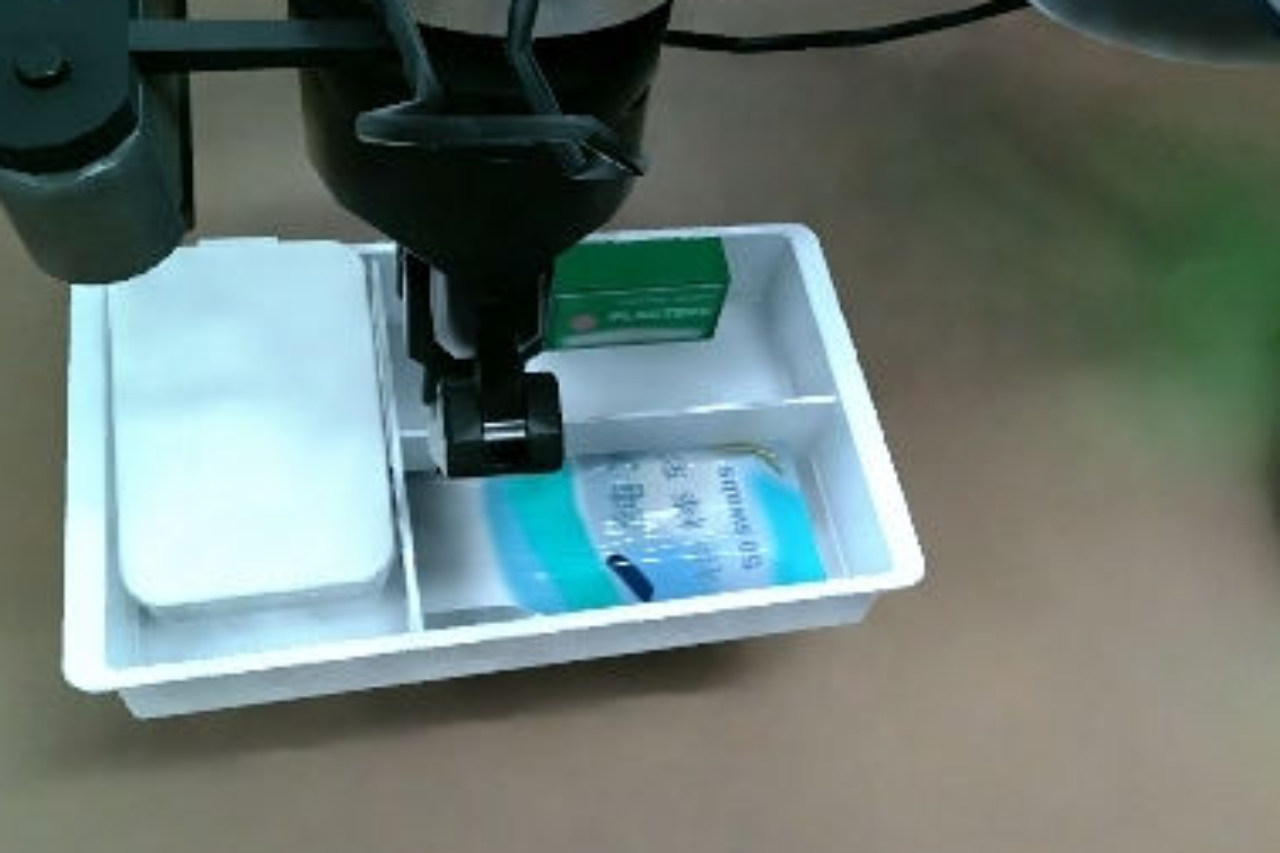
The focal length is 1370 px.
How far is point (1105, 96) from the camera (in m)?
0.73
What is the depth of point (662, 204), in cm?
62.9
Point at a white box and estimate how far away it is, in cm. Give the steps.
Position in the image: (218, 421)
Endpoints: (223, 240), (263, 611)
Span in the image = sqrt((263 - 223)^2 + (611 - 240)^2) = 373 px
Real span ≈ 11.3 cm
Distance = focal length * real span / span in the image = 1370 * 11.3 / 373 = 41.5 cm
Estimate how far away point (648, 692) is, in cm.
49.7
